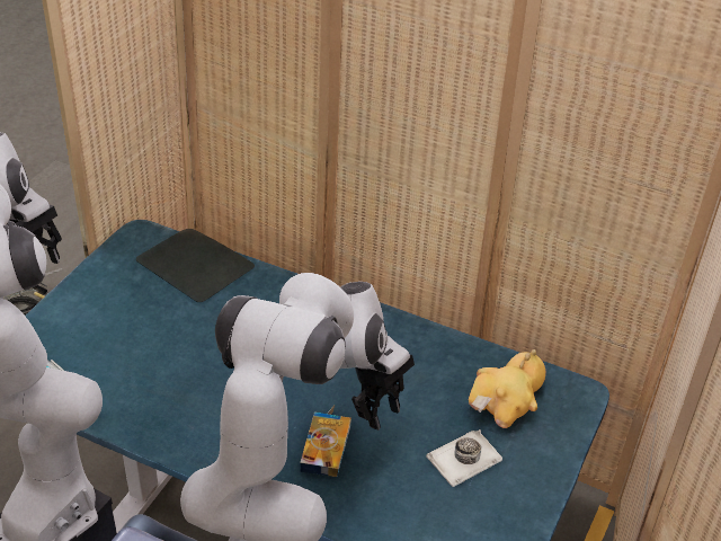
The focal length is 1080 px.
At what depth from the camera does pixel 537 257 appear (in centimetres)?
282.9

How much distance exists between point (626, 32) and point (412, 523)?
1.149m

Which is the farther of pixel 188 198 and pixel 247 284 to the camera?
pixel 188 198

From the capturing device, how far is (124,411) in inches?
97.42

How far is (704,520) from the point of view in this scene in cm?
227.6

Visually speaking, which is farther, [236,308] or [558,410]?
[558,410]

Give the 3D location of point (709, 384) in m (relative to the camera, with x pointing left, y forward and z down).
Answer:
(-0.685, 2.133, 0.225)

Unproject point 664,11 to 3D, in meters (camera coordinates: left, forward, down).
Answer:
(-0.638, 2.278, -0.543)

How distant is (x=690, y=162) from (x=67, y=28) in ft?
4.867

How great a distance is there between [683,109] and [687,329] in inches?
19.73

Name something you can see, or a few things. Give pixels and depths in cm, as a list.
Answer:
- dark grey mat (171,258): 288.3 cm
- yellow snack box (313,462): 234.7 cm
- yellow plush toy (497,397): 243.8 cm
- white flat rectangular slab (452,473): 236.7 cm

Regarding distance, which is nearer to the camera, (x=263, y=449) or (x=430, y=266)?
(x=263, y=449)

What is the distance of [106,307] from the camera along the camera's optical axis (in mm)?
2736

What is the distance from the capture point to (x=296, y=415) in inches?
97.87

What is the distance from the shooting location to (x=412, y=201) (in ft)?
9.500

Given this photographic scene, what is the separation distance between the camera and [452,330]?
8.908ft

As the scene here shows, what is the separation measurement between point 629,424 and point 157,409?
1338 millimetres

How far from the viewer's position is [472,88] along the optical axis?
2.610 meters
